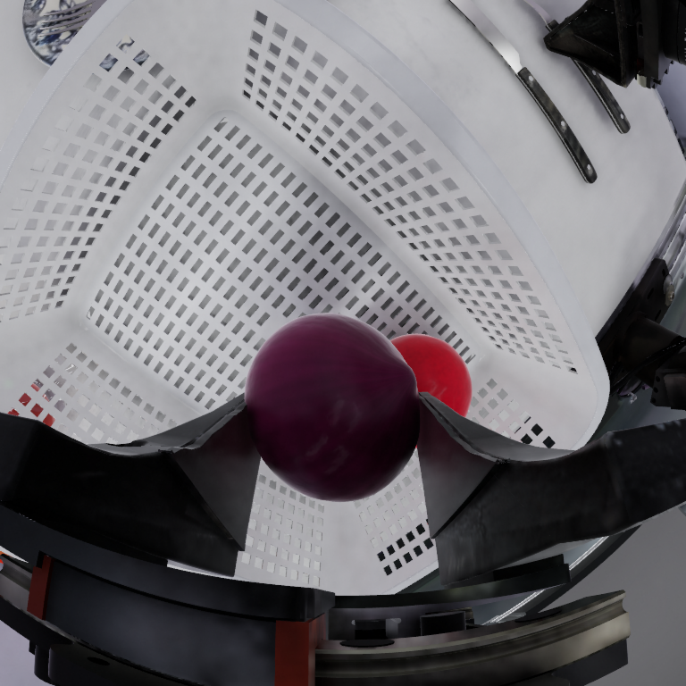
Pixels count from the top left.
nearer of the knife near (x=547, y=108) and the purple fake food near (x=365, y=406): The purple fake food
depth of the white plastic basket near (x=204, y=63): 12cm
depth offset point (x=355, y=4) relative to point (x=483, y=535): 8cm
point (x=475, y=355) depth value: 27cm
point (x=574, y=111) z distance from camera: 20cm
range to point (x=141, y=482): 6cm
